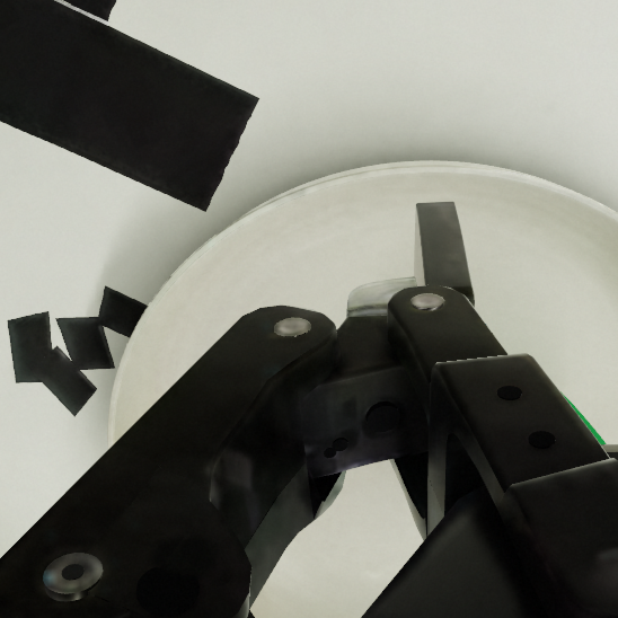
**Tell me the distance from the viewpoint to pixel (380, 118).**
Around 34.3 cm.

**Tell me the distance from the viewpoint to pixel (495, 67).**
Around 33.2 cm.

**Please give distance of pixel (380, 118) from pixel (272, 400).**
Around 24.8 cm.

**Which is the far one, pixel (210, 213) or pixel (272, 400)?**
Pixel (210, 213).

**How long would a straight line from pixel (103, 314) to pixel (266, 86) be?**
Around 11.7 cm.

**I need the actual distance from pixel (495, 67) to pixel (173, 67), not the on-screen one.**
Around 11.6 cm.

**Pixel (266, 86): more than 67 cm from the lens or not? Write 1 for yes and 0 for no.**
0

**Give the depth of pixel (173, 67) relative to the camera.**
Around 33.7 cm.

